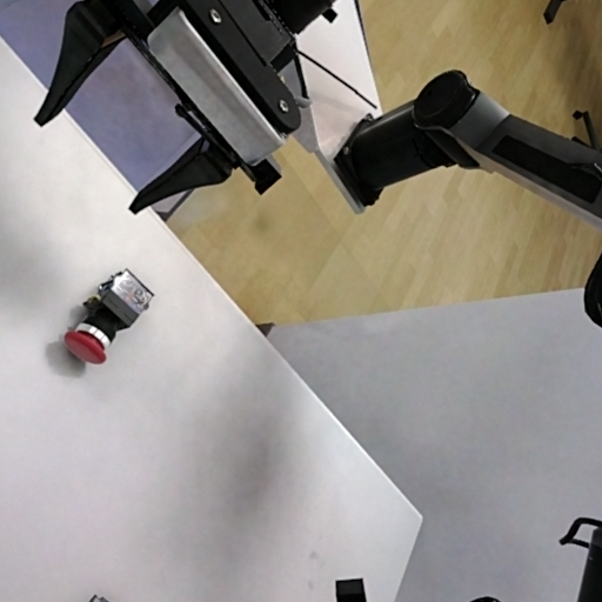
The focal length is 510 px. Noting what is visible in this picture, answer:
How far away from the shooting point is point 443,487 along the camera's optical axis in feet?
2.419

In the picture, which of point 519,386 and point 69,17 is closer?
point 69,17

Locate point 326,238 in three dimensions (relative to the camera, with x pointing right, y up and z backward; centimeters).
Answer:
(7.9, 20.8, -175.6)

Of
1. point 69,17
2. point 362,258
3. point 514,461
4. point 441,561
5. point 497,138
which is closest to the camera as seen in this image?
point 69,17

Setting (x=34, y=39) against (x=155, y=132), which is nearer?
(x=34, y=39)

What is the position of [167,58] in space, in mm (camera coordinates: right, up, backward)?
(-56, 101, -216)

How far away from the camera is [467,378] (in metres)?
0.864

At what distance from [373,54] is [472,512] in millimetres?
1858

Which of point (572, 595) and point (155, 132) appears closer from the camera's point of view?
point (572, 595)

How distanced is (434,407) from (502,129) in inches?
19.15

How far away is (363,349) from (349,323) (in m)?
0.114

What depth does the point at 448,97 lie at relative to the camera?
531mm

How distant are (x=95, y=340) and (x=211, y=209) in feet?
3.547

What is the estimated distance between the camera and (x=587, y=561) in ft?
1.125

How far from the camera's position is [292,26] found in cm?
27.4

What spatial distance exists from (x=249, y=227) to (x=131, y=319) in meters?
1.132

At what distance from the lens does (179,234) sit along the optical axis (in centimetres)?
133.8

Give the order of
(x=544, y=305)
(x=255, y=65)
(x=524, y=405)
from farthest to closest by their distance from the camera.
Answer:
(x=544, y=305), (x=524, y=405), (x=255, y=65)

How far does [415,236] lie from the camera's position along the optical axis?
7.048ft

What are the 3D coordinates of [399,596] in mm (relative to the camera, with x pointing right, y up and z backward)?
(126, -385, -654)

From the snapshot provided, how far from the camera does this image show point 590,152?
0.442 metres

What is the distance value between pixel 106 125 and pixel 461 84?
75.9 centimetres

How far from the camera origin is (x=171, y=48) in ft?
0.698
